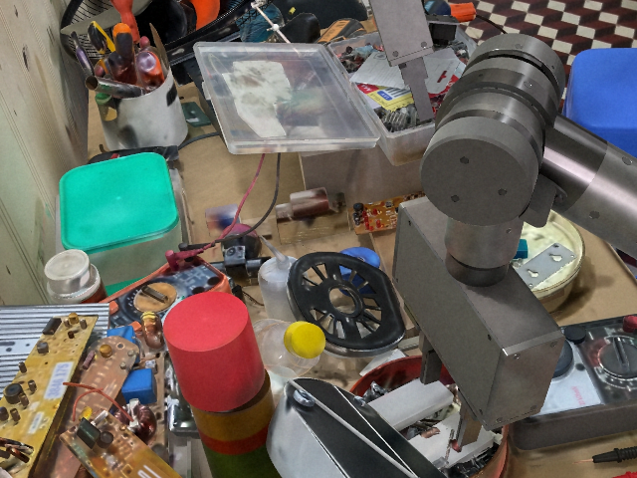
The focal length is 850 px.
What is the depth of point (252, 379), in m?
0.595
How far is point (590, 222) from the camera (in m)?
0.438
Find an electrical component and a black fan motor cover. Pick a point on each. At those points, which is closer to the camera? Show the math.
Electrical component: at (297, 217), depth ~ 98.9 cm
Black fan motor cover: at (379, 344), depth ~ 83.1 cm
Depths: 83.1 < 98.9
Closer: black fan motor cover
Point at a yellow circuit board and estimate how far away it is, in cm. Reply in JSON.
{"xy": [23, 403], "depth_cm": 61.7}
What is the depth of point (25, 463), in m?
0.575
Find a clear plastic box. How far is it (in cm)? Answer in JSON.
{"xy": [321, 106], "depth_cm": 98.8}
